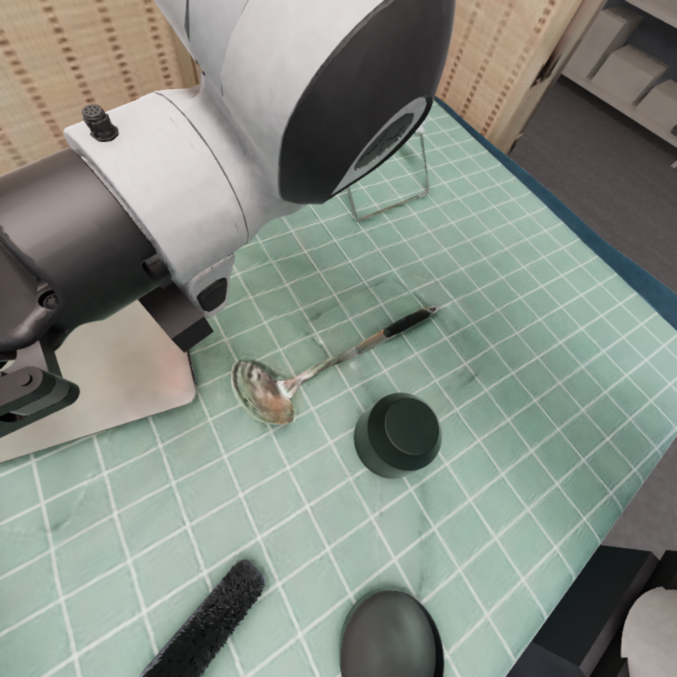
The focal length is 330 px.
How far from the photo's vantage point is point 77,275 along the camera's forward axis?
14.8 centimetres

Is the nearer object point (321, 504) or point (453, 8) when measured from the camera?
point (453, 8)

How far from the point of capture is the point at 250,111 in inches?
4.80

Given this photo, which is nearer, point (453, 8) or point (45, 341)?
point (453, 8)

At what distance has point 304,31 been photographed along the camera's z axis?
0.10 m

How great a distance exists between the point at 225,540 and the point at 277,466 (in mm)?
72

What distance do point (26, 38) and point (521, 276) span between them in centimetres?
71.8

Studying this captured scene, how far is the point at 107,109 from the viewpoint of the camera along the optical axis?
521 mm

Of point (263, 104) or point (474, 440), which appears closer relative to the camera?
point (263, 104)

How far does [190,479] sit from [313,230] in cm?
33.6

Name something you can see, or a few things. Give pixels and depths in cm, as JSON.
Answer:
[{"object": "silver ladle", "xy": [250, 397], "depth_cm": 32.9}, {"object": "brush", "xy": [206, 628], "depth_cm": 25.1}, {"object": "black dice cup", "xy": [383, 431], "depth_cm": 28.3}]

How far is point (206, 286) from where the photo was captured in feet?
0.71

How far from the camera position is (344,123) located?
4.62 inches

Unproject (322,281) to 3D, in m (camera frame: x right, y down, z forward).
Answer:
(-0.021, -0.073, 0.423)

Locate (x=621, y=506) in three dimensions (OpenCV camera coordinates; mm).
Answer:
(300, 178, 351)

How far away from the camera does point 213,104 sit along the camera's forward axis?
0.507 feet

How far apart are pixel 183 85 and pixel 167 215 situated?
1.939ft

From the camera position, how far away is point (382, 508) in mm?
315
